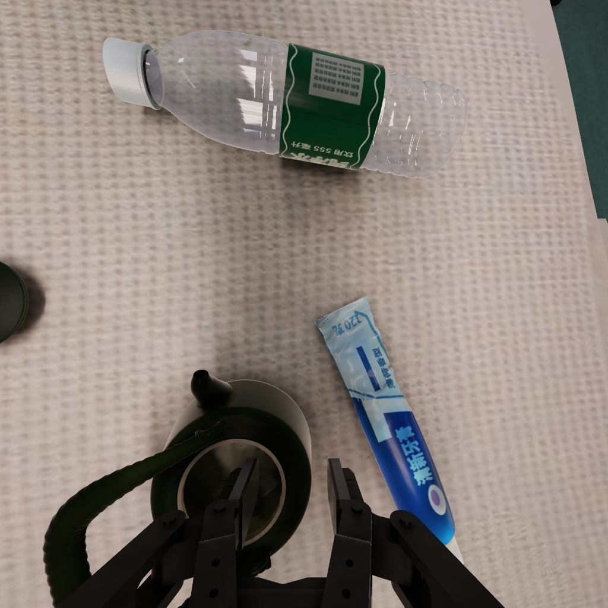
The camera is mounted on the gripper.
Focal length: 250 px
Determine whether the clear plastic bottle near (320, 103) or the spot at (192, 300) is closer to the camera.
The clear plastic bottle near (320, 103) is closer.
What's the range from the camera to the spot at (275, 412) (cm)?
Looks like 14.9 cm.
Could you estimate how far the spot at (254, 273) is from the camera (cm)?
Its depth is about 20.0 cm.
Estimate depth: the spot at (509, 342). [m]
Somewhere near 0.228 m.
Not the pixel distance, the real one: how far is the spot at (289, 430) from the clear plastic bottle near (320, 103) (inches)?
The distance is about 7.7 in.
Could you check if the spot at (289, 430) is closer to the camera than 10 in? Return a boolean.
true
